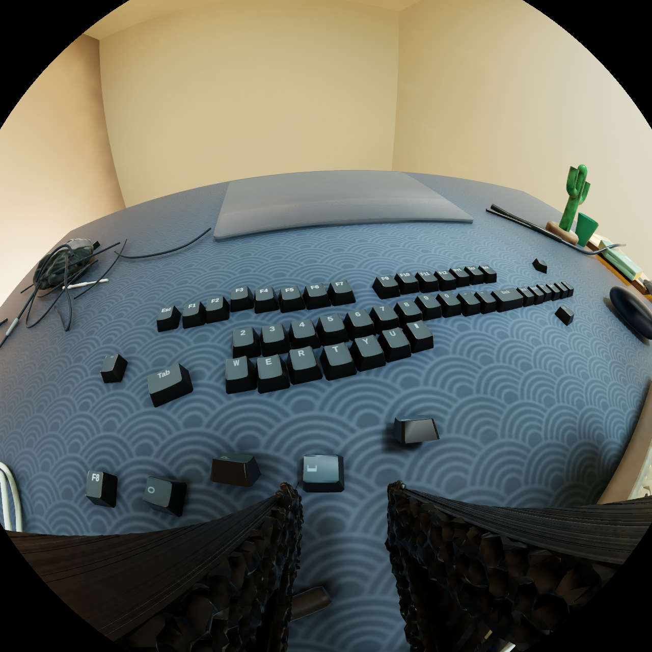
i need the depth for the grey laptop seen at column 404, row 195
That's 36.2 cm.
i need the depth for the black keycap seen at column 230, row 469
That's 8.8 cm.
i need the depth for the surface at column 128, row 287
That's 21.3 cm.
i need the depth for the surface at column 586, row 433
That's 9.9 cm.
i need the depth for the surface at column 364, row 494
That's 9.7 cm.
